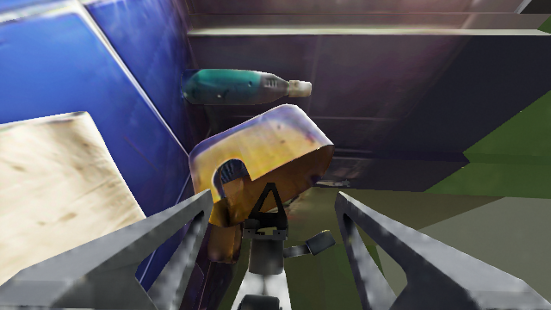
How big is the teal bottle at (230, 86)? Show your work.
True size ≈ 22.6 cm
Endpoints: (181, 86), (289, 86)
Size in pixels = 289 − 181 = 108 px
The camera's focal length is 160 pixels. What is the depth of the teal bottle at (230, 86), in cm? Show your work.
Distance = focal length × true size / size in pixels = 160 × 22.6 / 108 = 33.5 cm
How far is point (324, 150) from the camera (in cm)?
23.8
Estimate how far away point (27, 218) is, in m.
0.14
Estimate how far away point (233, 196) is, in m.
0.32
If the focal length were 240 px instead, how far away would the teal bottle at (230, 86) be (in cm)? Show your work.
Distance = focal length × true size / size in pixels = 240 × 22.6 / 108 = 50.2 cm
